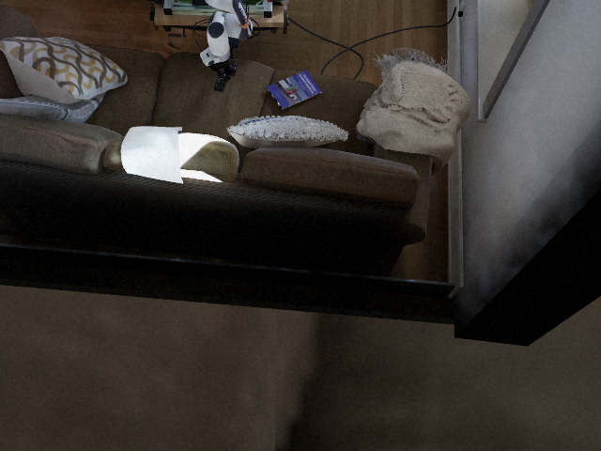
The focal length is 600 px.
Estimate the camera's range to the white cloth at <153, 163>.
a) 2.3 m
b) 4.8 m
a) 2.3 m
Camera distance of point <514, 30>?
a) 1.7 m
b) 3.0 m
b) 3.0 m
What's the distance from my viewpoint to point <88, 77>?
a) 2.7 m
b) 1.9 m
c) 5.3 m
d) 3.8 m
a) 2.7 m
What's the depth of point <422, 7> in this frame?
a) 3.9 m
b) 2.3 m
a) 3.9 m
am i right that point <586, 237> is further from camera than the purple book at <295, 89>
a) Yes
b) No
b) No
